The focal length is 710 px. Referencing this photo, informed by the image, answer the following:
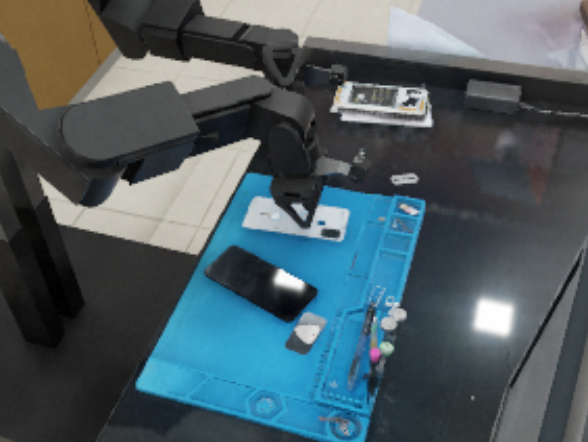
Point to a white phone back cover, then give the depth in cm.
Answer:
(340, 215), 114.5 cm

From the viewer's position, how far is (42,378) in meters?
1.538

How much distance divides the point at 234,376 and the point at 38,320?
2.512 ft

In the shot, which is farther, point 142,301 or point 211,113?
point 142,301

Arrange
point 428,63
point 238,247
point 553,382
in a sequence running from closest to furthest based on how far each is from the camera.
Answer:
1. point 553,382
2. point 238,247
3. point 428,63

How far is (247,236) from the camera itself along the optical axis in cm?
111.7

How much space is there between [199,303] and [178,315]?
0.036 m

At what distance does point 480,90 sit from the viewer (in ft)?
4.394

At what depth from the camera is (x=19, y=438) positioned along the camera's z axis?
143.0 cm

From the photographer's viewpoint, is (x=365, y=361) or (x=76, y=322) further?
(x=76, y=322)

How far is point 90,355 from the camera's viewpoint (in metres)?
1.582

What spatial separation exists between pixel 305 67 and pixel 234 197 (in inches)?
9.72

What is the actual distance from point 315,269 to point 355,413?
0.249m

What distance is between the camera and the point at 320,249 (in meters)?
1.096

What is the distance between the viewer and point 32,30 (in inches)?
91.40

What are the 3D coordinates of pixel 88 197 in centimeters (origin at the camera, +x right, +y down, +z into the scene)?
(-24.7, -2.9, 84.3)

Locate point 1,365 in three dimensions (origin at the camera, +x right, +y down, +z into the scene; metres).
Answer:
(-0.664, 0.329, 1.562)

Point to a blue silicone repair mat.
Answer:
(232, 332)

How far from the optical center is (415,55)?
1398mm
